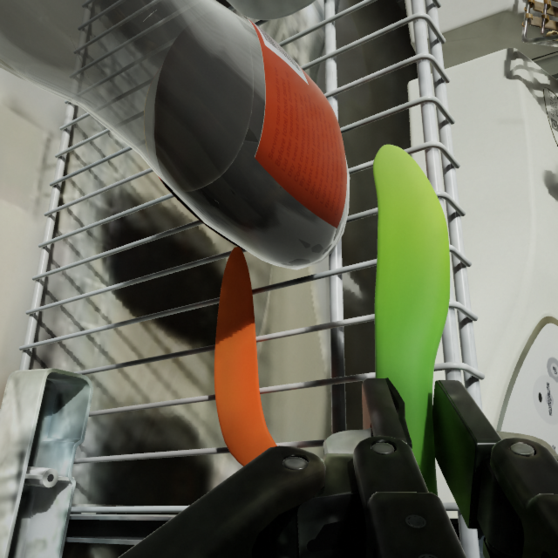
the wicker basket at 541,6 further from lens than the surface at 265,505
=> Yep.
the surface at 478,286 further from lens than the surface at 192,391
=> Nope.
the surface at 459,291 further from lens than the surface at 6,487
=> Nope.
